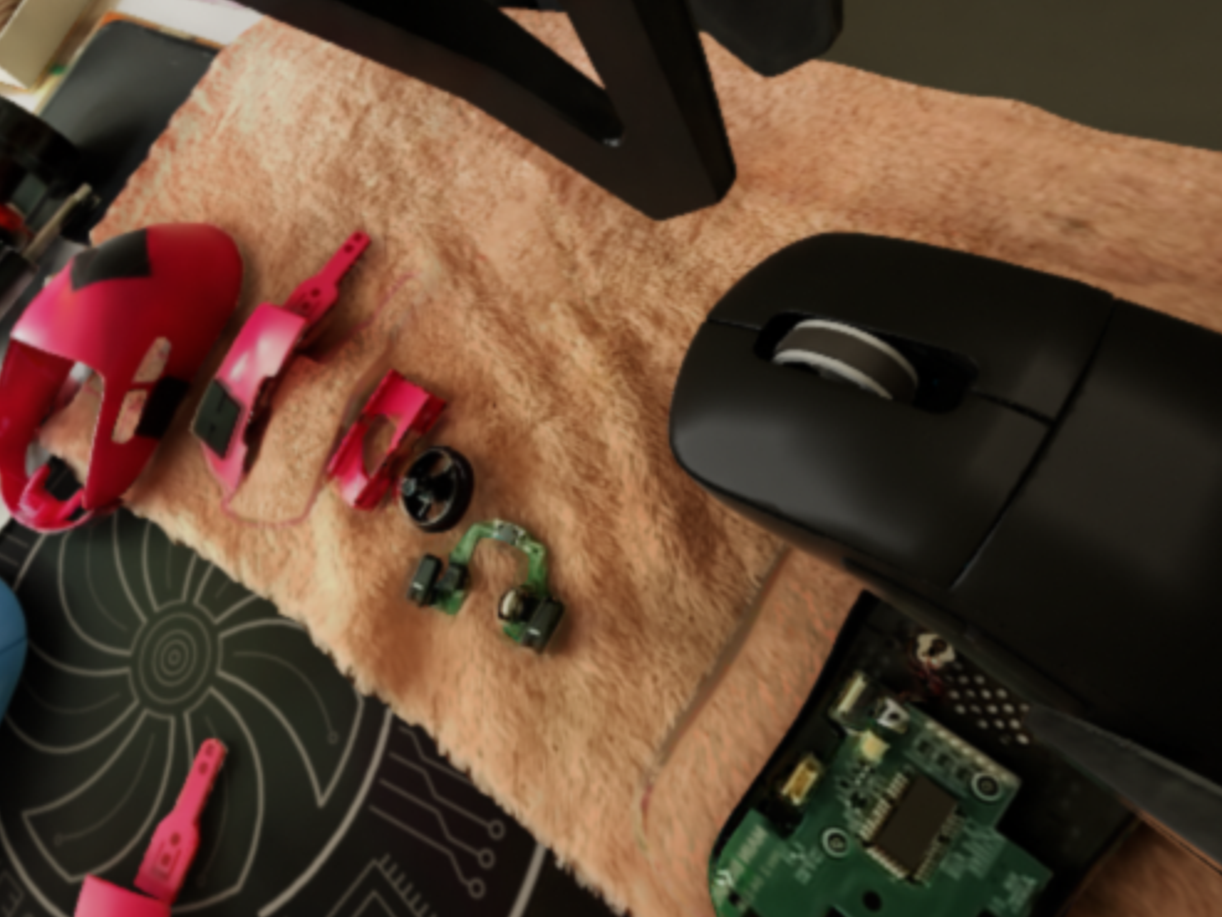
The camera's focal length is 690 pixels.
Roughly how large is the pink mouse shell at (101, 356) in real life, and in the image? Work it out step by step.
Physical size: about 11.7 cm
Edge pixels: (12, 516), (177, 223)
Apparent size = sqrt((177 - 12)^2 + (516 - 223)^2) = 336 px
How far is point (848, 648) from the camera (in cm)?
15.3
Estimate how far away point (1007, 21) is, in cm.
43.5
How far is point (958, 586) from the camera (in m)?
0.10
